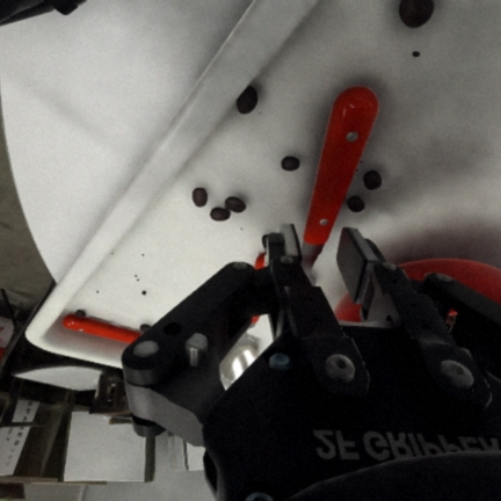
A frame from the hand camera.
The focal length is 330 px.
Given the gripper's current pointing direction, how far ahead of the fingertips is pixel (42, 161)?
1 centimeter
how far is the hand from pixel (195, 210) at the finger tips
7 centimeters
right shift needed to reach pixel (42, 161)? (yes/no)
no
